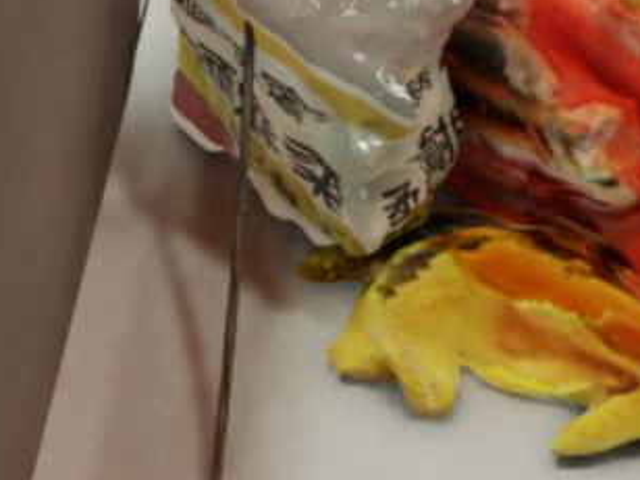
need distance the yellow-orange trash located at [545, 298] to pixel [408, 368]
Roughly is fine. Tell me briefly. Approximately 7 centimetres.
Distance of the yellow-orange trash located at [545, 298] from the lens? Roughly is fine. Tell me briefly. 131 centimetres or so.
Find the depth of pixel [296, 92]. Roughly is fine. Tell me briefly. Around 130 centimetres.
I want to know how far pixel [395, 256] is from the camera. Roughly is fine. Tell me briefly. Roughly 132 centimetres from the viewpoint.
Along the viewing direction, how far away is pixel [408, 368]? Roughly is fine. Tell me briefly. Depth: 128 centimetres.
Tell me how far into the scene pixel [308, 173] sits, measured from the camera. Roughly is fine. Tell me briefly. The camera is 132 centimetres from pixel [308, 173].
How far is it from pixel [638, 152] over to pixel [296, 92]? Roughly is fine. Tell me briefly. It comes to 15 centimetres.
